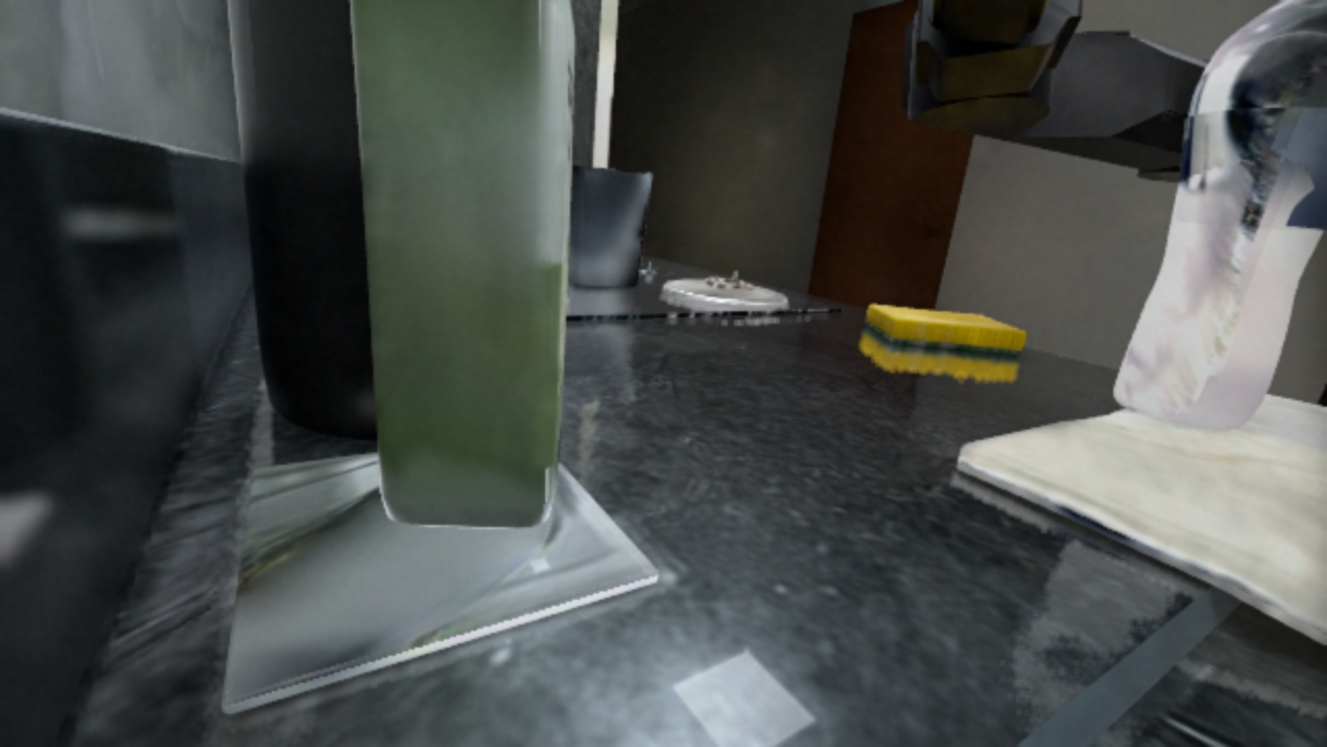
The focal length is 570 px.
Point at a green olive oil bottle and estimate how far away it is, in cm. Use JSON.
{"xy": [477, 140], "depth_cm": 12.6}
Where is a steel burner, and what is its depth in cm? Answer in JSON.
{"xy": [728, 289], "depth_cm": 58.9}
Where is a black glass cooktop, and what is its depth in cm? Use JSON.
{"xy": [585, 310], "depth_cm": 47.0}
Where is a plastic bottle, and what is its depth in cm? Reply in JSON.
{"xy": [1247, 117], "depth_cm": 26.5}
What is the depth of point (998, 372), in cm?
41.2
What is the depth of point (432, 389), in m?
0.141
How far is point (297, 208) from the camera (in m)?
0.188
